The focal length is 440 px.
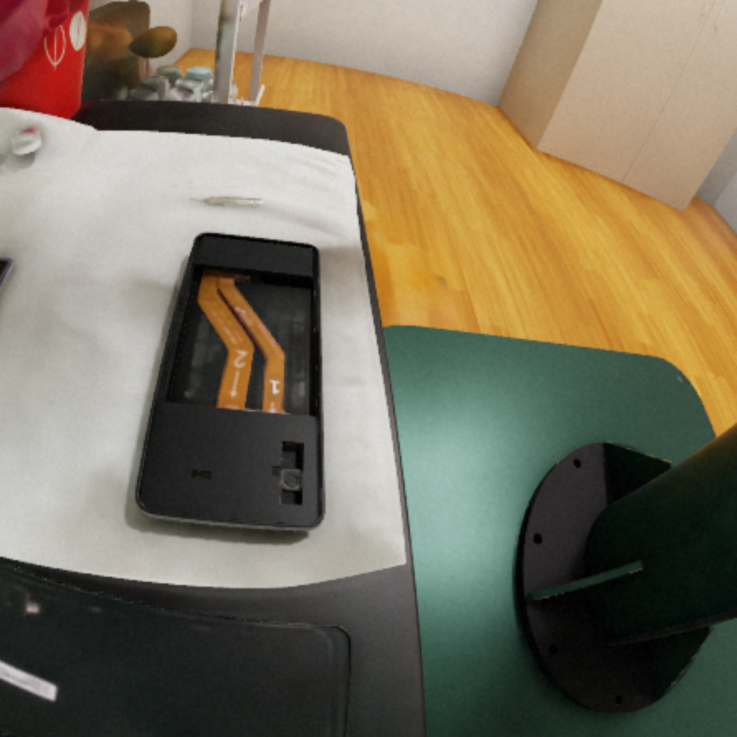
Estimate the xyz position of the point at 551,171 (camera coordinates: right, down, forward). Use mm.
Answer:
(710, -721, 1437)

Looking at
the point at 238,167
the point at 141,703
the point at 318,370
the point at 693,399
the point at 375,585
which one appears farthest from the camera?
the point at 693,399

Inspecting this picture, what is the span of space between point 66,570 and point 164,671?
0.061 m

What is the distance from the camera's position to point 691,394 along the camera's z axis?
0.480 metres

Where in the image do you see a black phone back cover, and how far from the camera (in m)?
(235, 732), 0.128 m

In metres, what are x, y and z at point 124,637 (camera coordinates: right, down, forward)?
(-0.095, 0.114, 0.137)

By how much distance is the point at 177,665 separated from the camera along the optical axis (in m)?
0.138

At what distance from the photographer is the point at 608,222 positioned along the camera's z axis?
1319 millimetres

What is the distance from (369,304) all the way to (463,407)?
0.140 meters

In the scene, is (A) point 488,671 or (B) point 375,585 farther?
(A) point 488,671

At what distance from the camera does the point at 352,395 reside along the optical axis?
23.8 cm

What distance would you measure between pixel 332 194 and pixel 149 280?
0.173 m

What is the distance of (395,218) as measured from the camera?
940 mm

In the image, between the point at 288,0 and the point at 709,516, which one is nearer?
the point at 709,516

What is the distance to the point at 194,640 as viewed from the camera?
146mm

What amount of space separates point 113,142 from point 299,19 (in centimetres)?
164.9

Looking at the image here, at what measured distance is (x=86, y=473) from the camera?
0.170m

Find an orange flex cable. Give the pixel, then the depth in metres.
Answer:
(240,357), 0.221 metres

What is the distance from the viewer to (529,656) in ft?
0.838
